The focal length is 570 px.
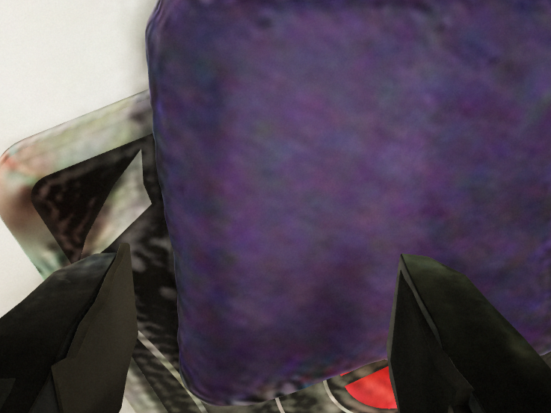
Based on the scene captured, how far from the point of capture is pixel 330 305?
0.138 meters

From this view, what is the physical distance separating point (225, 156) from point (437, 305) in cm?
4.9

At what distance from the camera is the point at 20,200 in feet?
0.397

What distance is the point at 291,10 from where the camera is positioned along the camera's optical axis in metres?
0.105

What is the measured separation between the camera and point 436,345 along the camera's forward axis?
8.6 centimetres

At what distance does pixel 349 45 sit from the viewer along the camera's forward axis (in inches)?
4.30

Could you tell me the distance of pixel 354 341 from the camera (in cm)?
14.5

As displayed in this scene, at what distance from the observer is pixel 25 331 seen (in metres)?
0.087

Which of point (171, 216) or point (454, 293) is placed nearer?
point (454, 293)

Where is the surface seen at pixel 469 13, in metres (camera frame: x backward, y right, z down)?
(-0.115, 0.039, -0.039)

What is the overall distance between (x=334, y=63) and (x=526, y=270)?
81 millimetres

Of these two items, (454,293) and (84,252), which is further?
(84,252)

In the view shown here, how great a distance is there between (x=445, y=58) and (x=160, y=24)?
0.058m

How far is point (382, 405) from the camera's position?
0.603 feet

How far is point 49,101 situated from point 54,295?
0.043 m

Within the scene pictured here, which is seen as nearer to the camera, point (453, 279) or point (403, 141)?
point (453, 279)

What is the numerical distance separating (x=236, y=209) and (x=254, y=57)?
1.23 inches

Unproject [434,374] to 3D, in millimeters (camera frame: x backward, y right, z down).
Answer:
(-82, 23, 24)

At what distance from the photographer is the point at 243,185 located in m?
0.116

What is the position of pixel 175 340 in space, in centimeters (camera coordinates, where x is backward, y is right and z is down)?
(-14.9, -2.6, 3.5)

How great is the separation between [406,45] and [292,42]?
2.4cm
